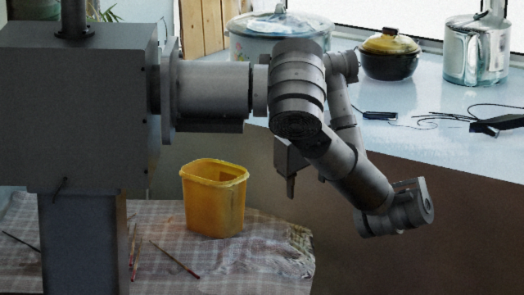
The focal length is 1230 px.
Q: Would you mind estimating how wide the yellow pot lid at pixel column 393, row 43 is, in cm?
A: 12
Q: How far away does the yellow pot lid at pixel column 393, row 43 sit from the point where this was shot, in cm?
A: 325
Q: Give me the width of the lidded cylindrical container at pixel column 482, row 34, please. Report lengths in cm.
A: 17
Q: How much is the width of the yellow plastic container at pixel column 201, row 179, in cm?
A: 14
